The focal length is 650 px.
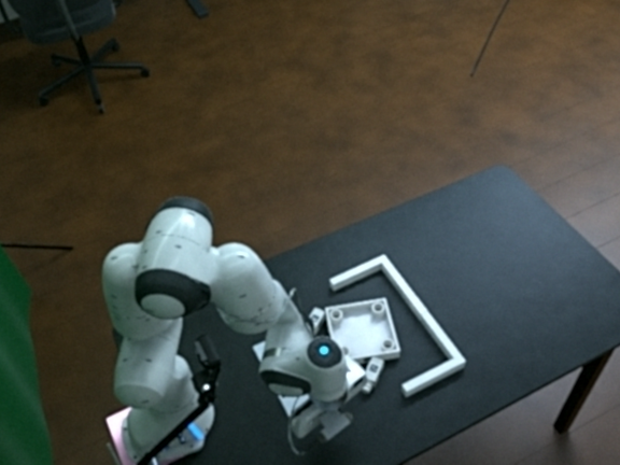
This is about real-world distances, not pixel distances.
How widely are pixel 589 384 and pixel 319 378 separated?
42.85 inches

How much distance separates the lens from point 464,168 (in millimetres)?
3101

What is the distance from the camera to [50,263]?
289.3cm

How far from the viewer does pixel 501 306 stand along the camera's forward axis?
1.731 metres

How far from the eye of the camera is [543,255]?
1.829 m

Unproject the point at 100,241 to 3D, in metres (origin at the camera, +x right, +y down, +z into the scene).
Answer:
(-0.959, 0.042, 2.956)

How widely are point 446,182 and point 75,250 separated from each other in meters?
1.735

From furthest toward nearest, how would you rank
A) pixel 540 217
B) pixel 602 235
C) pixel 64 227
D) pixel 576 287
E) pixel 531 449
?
pixel 64 227
pixel 602 235
pixel 531 449
pixel 540 217
pixel 576 287

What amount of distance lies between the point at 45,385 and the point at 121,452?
112.9cm

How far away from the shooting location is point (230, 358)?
1.681 m

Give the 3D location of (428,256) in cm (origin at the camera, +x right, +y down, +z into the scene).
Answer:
(33.8, 6.9, 185.3)

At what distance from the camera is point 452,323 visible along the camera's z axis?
67.20 inches

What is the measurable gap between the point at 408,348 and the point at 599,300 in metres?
0.524

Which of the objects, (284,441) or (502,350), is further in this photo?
(502,350)

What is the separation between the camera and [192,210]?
1.084 meters

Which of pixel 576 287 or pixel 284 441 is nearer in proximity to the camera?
pixel 284 441

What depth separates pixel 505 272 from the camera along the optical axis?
70.86 inches
